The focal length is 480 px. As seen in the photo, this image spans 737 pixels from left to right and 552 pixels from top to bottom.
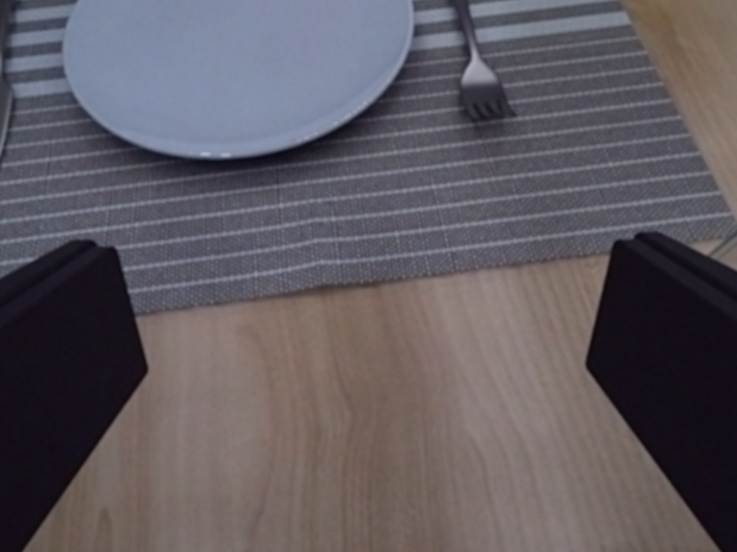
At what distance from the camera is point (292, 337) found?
0.727ft

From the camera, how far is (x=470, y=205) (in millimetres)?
251

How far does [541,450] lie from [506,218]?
0.374ft

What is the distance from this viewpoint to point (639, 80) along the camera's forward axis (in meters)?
0.288

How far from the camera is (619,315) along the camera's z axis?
6.8 cm

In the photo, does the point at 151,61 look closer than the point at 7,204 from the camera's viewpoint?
No

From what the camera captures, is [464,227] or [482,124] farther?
[482,124]

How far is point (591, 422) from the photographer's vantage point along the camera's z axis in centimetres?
20.1

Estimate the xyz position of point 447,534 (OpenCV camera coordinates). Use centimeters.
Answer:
(3.1, 10.3, 18.2)

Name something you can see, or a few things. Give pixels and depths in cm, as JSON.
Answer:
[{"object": "white round plate", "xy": [312, 10], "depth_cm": 30.8}, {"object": "silver metal fork", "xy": [479, 89], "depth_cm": 28.2}]

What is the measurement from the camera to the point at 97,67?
11.16 inches

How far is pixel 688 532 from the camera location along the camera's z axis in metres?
0.181

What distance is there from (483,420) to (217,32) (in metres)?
0.271

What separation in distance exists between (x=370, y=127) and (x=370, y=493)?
0.192 m

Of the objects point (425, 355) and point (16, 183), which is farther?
point (16, 183)

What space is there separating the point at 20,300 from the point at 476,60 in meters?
0.289

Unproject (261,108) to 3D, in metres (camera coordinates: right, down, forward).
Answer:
(-0.059, -0.091, 0.272)

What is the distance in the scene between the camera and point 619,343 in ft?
0.222
